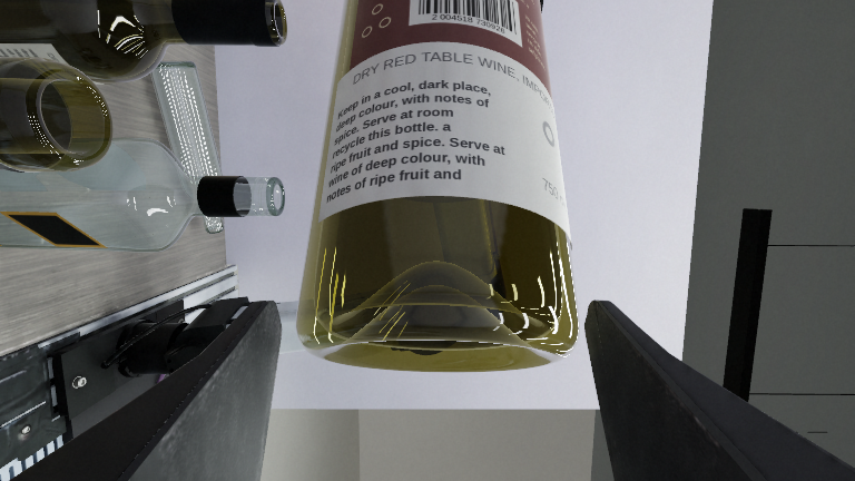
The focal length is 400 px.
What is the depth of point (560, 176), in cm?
10.5
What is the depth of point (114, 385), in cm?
46.4
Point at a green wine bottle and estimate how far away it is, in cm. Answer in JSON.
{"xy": [395, 244], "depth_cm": 7.9}
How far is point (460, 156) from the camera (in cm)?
8.6
